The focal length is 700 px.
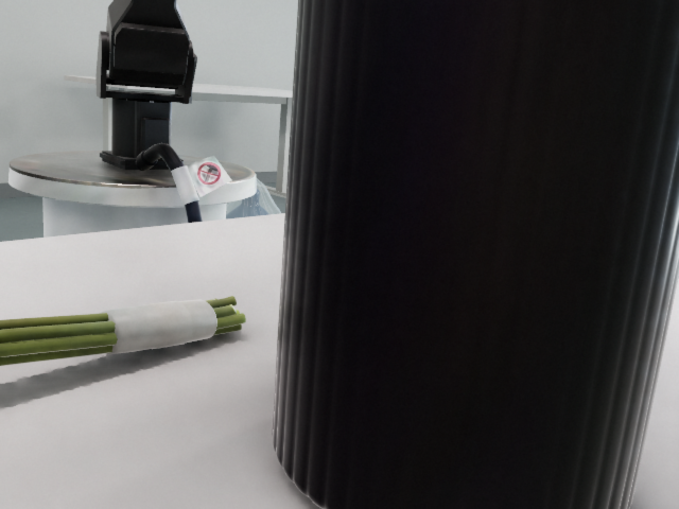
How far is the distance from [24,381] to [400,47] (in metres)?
0.15

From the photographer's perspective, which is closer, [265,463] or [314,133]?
[314,133]

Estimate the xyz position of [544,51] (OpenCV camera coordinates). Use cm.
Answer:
(3.5, -3.4, 11.8)

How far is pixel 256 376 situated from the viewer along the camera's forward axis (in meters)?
0.23

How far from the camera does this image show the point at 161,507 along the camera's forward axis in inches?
6.13

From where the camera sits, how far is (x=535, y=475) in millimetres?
139

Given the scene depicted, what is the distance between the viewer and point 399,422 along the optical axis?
140 millimetres

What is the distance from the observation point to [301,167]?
151mm

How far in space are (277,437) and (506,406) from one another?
0.06 meters

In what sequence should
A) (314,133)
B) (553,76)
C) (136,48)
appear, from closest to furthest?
(553,76)
(314,133)
(136,48)

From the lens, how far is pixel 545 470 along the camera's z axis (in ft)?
0.46

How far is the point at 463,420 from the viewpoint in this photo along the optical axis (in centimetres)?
13.6

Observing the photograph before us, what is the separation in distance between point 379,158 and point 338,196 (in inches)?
0.50

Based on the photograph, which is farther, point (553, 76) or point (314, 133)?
point (314, 133)

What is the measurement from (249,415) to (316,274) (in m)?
0.07

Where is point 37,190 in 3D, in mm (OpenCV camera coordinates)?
(-265, -56, 614)

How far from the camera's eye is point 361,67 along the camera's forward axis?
13.2 centimetres

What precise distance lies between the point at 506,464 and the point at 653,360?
0.04 metres

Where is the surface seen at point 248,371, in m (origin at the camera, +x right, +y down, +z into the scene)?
(-0.030, 0.038, 0.229)

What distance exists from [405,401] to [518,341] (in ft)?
0.08

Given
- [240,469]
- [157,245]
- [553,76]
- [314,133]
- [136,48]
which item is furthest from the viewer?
[136,48]

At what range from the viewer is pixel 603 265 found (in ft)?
0.43

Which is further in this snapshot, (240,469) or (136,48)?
(136,48)
